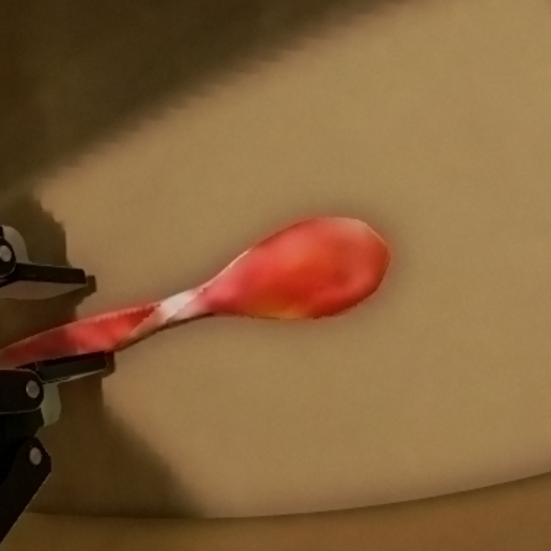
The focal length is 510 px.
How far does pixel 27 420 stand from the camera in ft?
0.41

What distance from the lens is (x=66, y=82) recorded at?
0.19 metres

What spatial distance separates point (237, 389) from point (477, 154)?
99 mm

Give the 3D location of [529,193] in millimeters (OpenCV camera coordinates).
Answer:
(69, -21, 125)

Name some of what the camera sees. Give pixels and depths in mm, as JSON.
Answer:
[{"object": "red spoon", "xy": [325, 249], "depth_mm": 143}]

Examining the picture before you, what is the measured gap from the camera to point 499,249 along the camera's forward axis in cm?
12.9

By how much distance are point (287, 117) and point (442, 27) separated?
5.5 cm

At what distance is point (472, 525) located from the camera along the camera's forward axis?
0.354ft

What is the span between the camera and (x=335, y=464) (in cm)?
14.5

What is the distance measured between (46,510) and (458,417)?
0.566ft

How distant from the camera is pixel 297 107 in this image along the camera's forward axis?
150 mm

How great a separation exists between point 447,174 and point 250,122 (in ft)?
0.21

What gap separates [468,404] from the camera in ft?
0.43

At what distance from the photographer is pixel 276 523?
0.14m

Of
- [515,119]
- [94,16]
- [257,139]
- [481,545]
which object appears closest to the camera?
[481,545]

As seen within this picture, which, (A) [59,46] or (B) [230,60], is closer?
(B) [230,60]

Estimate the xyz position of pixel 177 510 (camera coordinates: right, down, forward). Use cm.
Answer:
(-3.2, 8.4, 16.6)

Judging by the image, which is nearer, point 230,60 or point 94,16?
point 230,60
